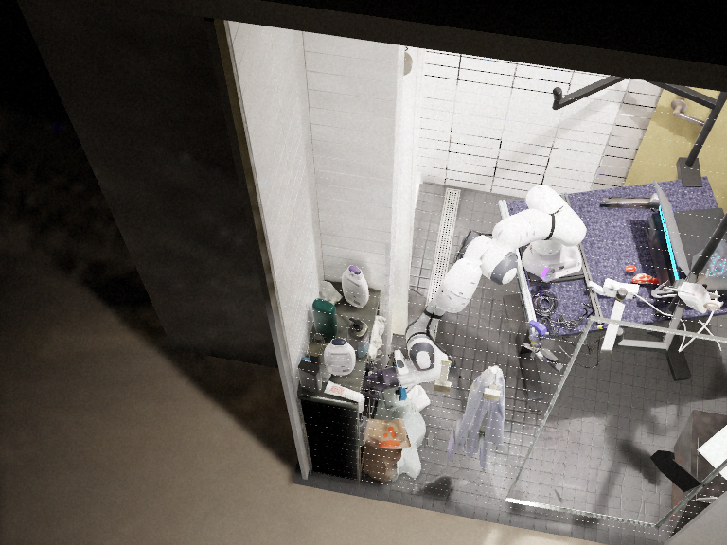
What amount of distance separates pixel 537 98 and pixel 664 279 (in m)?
0.985

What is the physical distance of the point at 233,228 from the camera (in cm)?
329.7

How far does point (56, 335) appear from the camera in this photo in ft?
14.616

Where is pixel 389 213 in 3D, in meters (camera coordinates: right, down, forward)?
(0.081, -0.184, 2.992)

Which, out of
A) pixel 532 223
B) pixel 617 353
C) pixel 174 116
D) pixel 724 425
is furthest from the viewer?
pixel 617 353

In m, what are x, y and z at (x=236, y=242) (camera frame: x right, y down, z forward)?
(-0.447, -0.105, 3.384)

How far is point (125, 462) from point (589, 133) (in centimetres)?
246.9

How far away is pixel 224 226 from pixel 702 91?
1.908 meters

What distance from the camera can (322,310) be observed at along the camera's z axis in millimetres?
3166

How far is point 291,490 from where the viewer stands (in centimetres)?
410.3

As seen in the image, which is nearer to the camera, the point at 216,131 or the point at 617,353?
the point at 216,131

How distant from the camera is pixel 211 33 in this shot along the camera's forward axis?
5.491ft

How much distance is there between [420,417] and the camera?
4156 mm

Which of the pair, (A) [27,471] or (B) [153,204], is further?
(A) [27,471]

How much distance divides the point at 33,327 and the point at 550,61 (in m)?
3.478

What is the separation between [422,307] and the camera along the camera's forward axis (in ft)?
14.577

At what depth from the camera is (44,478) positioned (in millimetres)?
4135
